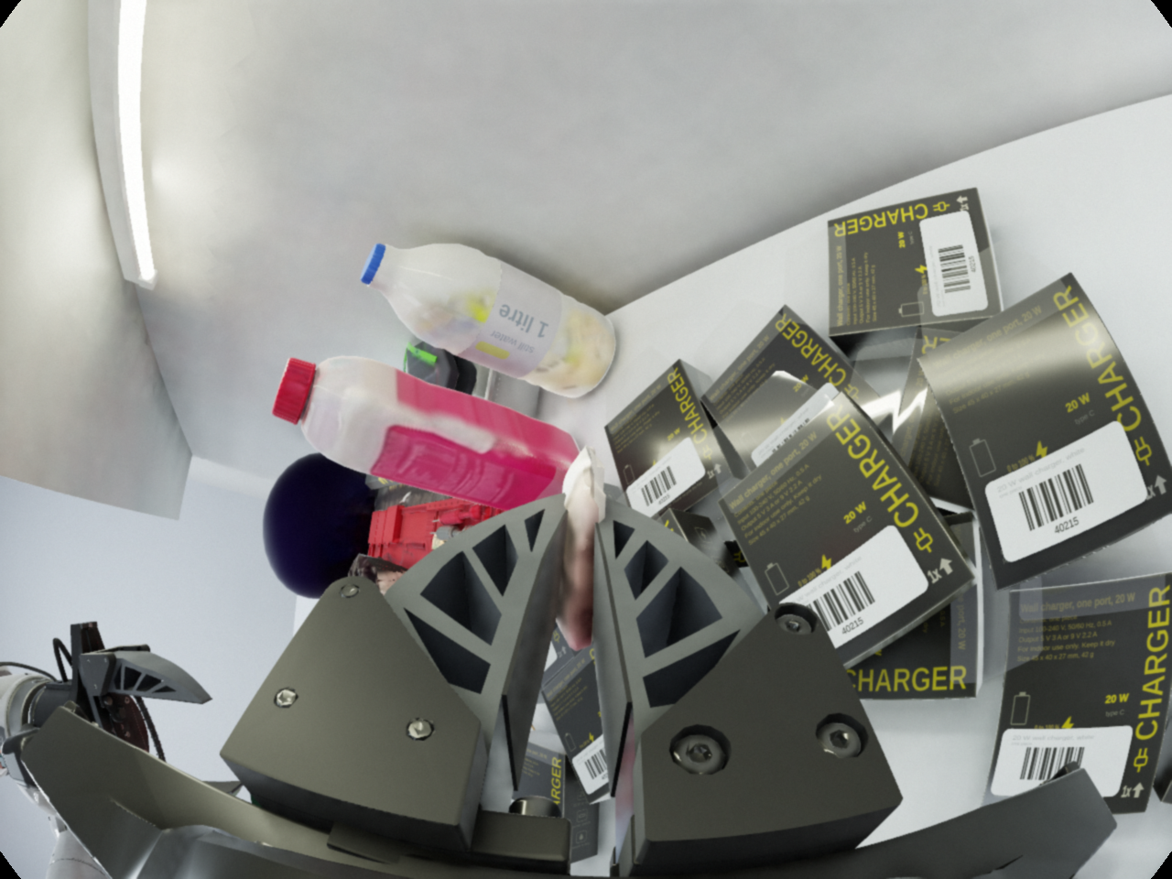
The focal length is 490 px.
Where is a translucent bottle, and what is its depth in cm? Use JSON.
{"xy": [565, 357], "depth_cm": 37.5}
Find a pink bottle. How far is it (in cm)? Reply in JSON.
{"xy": [524, 455], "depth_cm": 34.4}
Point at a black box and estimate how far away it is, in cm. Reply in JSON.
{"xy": [1007, 375], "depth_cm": 12.5}
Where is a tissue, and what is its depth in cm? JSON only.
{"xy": [576, 585], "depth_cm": 9.7}
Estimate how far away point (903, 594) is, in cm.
13.8
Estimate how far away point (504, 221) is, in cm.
32.3
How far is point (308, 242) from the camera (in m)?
0.341
